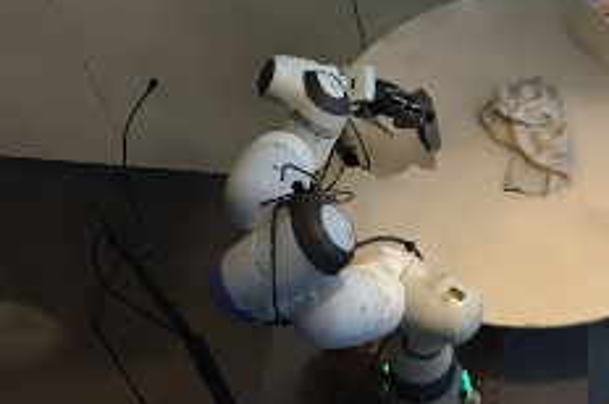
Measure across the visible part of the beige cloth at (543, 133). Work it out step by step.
Physical span ~ 13.8 cm
Endpoints: (504, 147), (569, 125)
Span in the image = sqrt((569 - 504)**2 + (147 - 125)**2) = 69 px
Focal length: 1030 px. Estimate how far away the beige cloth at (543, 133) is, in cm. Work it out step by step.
Distance = focal length * physical span / span in the image = 1030 * 13.8 / 69 = 206.0 cm
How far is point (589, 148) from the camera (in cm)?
203.5
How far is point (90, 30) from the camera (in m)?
3.253
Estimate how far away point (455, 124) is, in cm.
214.0
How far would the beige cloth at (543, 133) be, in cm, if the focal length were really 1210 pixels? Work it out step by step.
Distance = focal length * physical span / span in the image = 1210 * 13.8 / 69 = 242.0 cm
